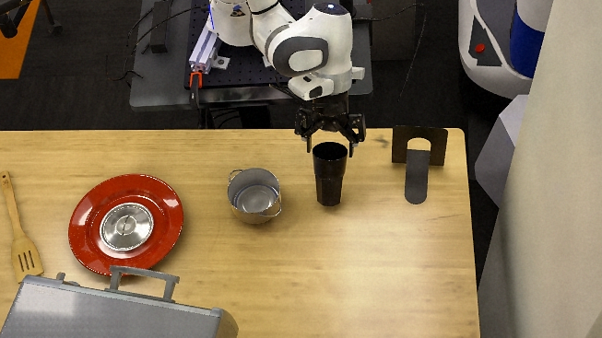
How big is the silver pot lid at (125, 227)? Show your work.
Actual size ≈ 12.1 cm
Edge pixels: (107, 246), (146, 207)
Size in pixels = √((146 − 107)² + (246 − 207)²) = 55 px
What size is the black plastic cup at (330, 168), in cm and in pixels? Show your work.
Actual size ≈ 14.2 cm
Edge pixels: (330, 142), (330, 206)
Size in pixels = 206 − 142 = 64 px
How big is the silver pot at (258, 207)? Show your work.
Actual size ≈ 12.6 cm
Edge pixels: (254, 167), (254, 223)
Size in pixels = 223 − 167 = 56 px
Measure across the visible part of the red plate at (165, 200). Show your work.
Actual size ≈ 25.7 cm
Edge pixels: (68, 235), (183, 212)
Size in pixels = √((183 − 68)² + (235 − 212)²) = 117 px
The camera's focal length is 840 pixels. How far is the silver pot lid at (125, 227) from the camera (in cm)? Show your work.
Depth = focal length × actual size / size in pixels = 840 × 12.1 / 55 = 184.8 cm
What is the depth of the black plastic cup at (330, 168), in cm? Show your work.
Depth = focal length × actual size / size in pixels = 840 × 14.2 / 64 = 186.4 cm
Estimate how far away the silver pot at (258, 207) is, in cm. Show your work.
Depth = focal length × actual size / size in pixels = 840 × 12.6 / 56 = 189.0 cm
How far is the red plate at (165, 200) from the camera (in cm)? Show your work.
Depth = focal length × actual size / size in pixels = 840 × 25.7 / 117 = 184.5 cm
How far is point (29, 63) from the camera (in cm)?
309.7
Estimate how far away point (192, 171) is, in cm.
195.2
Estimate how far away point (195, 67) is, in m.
2.071
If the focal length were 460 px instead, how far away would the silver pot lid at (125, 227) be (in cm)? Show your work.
Depth = focal length × actual size / size in pixels = 460 × 12.1 / 55 = 101.2 cm
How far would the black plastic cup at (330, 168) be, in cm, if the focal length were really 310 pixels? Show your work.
Depth = focal length × actual size / size in pixels = 310 × 14.2 / 64 = 68.8 cm
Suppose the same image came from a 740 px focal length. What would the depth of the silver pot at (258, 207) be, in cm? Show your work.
Depth = focal length × actual size / size in pixels = 740 × 12.6 / 56 = 166.5 cm
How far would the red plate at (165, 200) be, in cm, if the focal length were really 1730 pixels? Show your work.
Depth = focal length × actual size / size in pixels = 1730 × 25.7 / 117 = 380.0 cm
